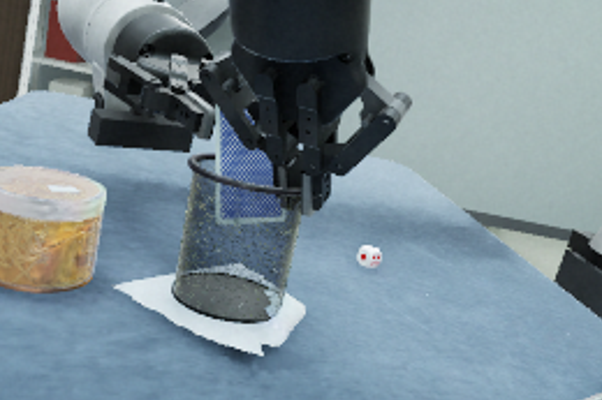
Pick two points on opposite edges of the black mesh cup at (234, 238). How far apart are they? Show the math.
Real size ≈ 7.6 cm
Edge pixels: (183, 232), (294, 247)
Size in pixels = √((294 - 183)² + (247 - 232)²) = 112 px
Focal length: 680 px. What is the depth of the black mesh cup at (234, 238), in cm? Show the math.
Distance = focal length · real size / size in pixels = 680 · 7.6 / 112 = 46.1 cm
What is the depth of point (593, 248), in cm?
84.0
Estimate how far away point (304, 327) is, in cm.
48.4
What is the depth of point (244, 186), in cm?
42.2
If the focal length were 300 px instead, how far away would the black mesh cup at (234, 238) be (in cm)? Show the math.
Distance = focal length · real size / size in pixels = 300 · 7.6 / 112 = 20.4 cm
